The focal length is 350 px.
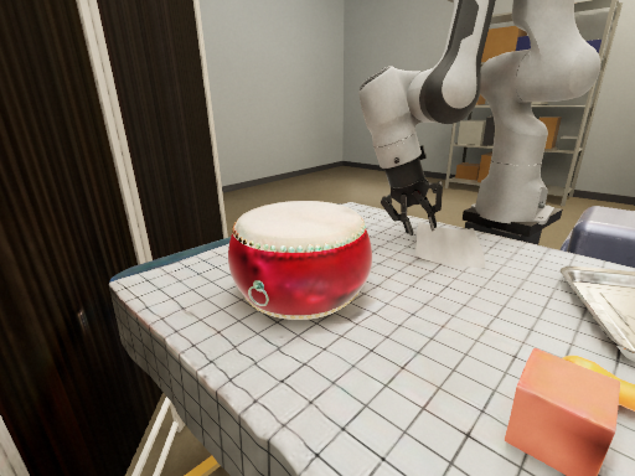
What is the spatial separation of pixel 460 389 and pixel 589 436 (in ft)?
0.42

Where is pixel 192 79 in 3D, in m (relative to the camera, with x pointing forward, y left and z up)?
(1.178, 0.424, 0.538)

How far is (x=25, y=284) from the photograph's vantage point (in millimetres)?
556

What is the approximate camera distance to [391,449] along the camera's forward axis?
1.084 feet

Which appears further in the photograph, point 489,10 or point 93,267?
point 93,267

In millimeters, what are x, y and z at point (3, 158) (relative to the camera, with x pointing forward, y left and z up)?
(522, 474, 121)

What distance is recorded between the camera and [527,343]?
0.47 meters

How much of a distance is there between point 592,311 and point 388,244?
0.39 meters

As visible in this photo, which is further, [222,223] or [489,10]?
[222,223]

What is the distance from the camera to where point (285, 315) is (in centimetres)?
51.2

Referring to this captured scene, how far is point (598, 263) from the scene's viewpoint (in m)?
0.69

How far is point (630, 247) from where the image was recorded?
2.530 ft

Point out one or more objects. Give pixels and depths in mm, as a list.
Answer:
- drum [268,255]: 471 mm
- orange red cube [559,402]: 294 mm
- thin rectangular sheet [429,248]: 758 mm

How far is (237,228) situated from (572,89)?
0.72 m

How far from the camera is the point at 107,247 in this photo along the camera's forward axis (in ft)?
2.60

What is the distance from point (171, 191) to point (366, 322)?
32.10 inches

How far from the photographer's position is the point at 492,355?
44.8cm

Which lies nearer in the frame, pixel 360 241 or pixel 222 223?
pixel 360 241
